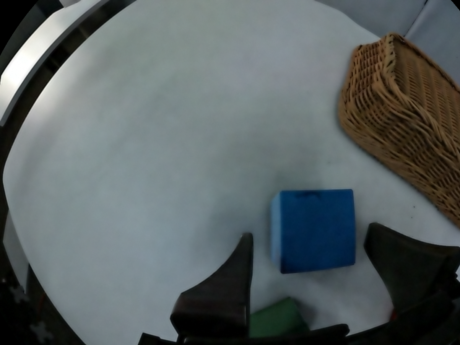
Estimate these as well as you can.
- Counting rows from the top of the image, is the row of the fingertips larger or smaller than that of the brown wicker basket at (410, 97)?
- The row number is larger for the fingertips.
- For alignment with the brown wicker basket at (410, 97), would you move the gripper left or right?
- From what I can see, right.
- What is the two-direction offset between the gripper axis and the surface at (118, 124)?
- It's 19.6 centimeters left and 8.2 centimeters up.
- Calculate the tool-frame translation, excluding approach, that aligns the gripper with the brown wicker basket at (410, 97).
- Move 10.6 centimeters right and 11.2 centimeters up.
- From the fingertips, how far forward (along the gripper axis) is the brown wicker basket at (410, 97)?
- Close to 3.8 centimeters.
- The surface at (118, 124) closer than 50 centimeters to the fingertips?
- yes
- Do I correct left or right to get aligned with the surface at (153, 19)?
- Left, that's it.
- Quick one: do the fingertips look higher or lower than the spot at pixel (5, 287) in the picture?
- The fingertips are higher in the picture.
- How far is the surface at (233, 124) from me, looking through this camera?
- That's 17.5 centimeters.
